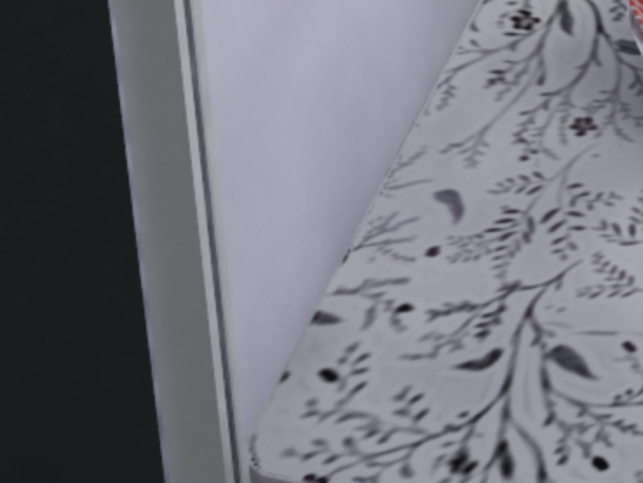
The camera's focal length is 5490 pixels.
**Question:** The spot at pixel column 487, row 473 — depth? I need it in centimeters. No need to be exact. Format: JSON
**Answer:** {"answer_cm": 276}

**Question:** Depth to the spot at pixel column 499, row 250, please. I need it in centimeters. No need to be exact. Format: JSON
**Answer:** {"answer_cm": 289}

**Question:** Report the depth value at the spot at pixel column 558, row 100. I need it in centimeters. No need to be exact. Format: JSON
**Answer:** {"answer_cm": 297}

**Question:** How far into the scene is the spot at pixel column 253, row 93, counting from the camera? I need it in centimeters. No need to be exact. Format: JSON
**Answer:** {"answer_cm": 270}

